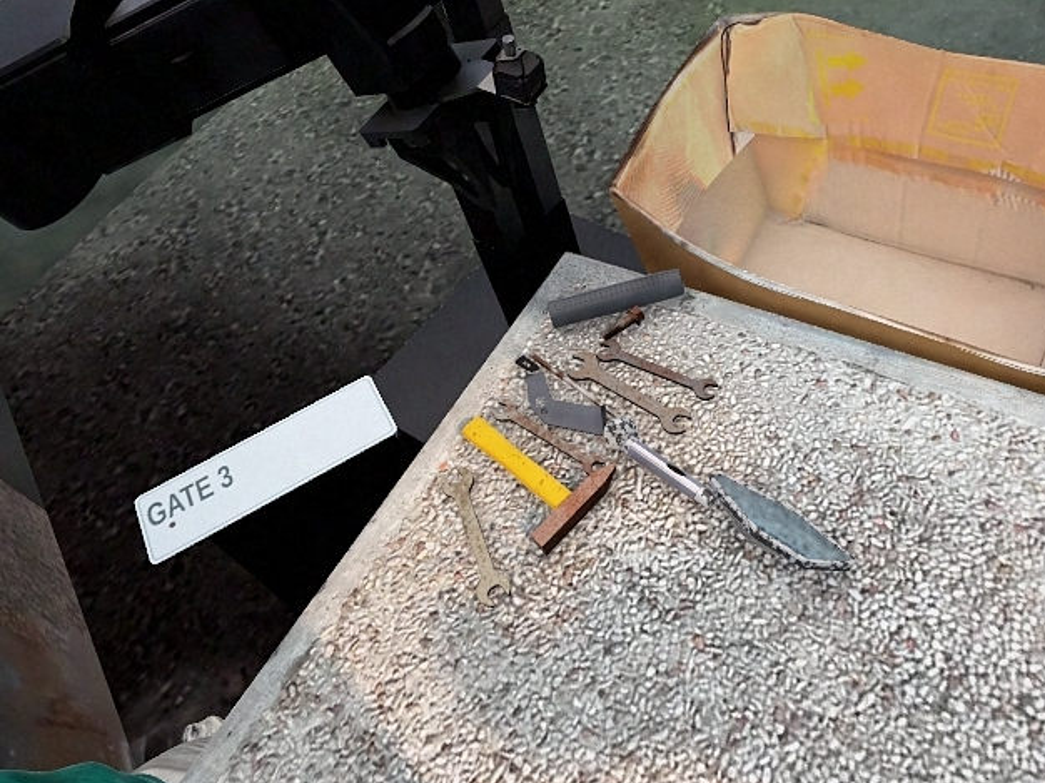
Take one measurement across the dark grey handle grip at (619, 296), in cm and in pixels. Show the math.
Physical span: about 12.8 cm
Edge pixels: (549, 315), (682, 281)
Span in the image = sqrt((682 - 549)^2 + (315 - 281)^2) = 137 px
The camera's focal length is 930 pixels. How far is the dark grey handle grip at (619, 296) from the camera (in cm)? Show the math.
Distance = focal length * physical span / span in the image = 930 * 12.8 / 137 = 86.9 cm
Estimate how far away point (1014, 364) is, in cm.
75.7
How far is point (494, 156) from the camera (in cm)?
134.1
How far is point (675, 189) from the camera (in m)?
1.026
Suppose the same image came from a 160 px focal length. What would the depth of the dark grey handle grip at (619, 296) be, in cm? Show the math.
Distance = focal length * physical span / span in the image = 160 * 12.8 / 137 = 14.9 cm
